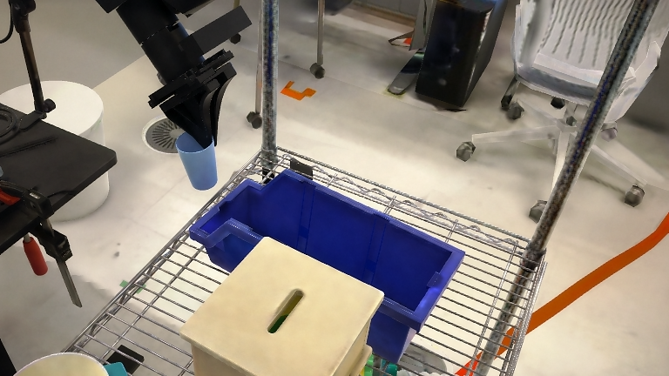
Q: Which one is more distant from the lens: the spot at (379, 278) or the spot at (572, 293)?
A: spot at (572, 293)
Q: I'd like the distance from the camera to the light blue cup seen at (196, 164). Give it in millimetres. Leave out the unit.
A: 799
Q: From the camera, how far is the spot at (205, 143), in millimetres? Leave out the unit.
A: 812
Q: Is the spot at (29, 141) farther from the camera than the spot at (606, 272), or is it the other way around?
A: spot at (606, 272)
